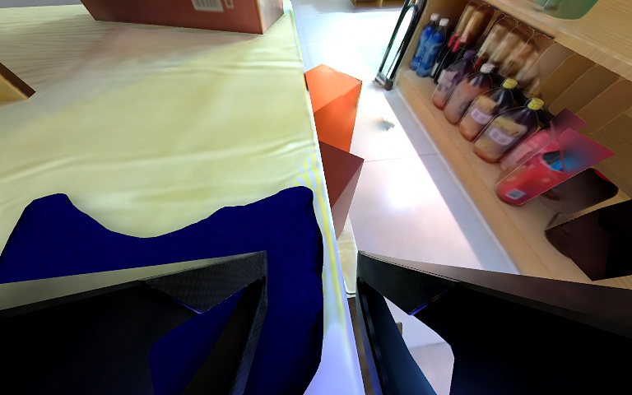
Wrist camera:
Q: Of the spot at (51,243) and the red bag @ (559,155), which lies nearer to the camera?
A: The spot at (51,243) is the nearer one.
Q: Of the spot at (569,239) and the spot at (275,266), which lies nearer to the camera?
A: The spot at (275,266) is the nearer one.
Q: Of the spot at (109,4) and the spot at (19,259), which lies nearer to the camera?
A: The spot at (19,259) is the nearer one.
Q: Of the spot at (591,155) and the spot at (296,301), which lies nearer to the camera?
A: The spot at (296,301) is the nearer one.
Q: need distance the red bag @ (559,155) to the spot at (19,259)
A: Best guess: 85.1 cm.
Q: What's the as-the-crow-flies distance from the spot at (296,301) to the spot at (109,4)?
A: ~52.5 cm
